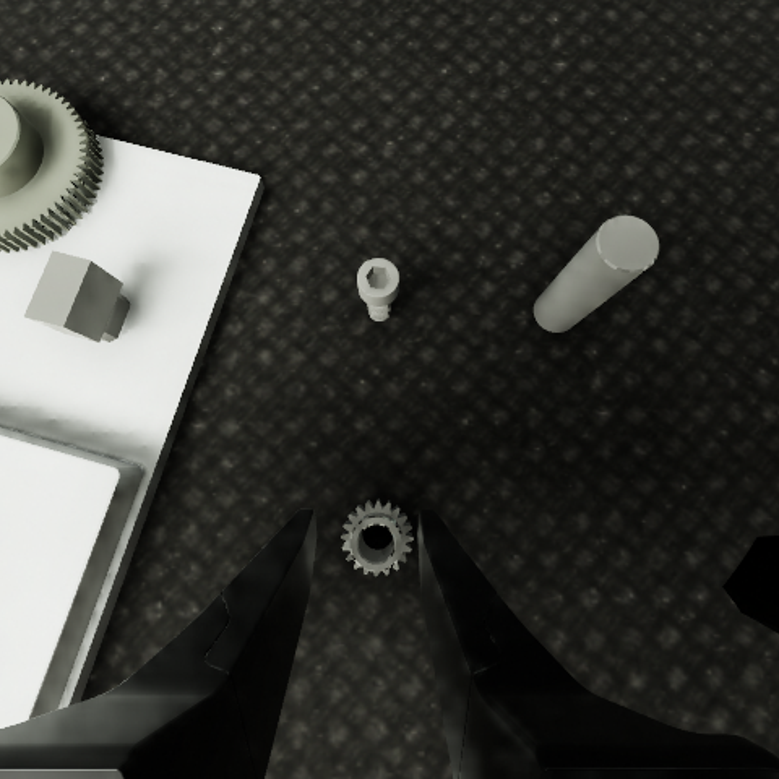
Prompt: Does the direction the gripper faces take it within 0.05 m of the grey peg at (x=615, y=250)? Write 1 for yes and 0 for no.
Response: 0

Prompt: can u tell if the large grey gear at (x=10, y=158) is left or right of gripper
Response: For the large grey gear at (x=10, y=158), it's left.

Prompt: Looking at the fingertips, which is closer: the small grey bolt at (x=382, y=283) or pixel (x=589, y=12)?
Response: The small grey bolt at (x=382, y=283) is nearest.

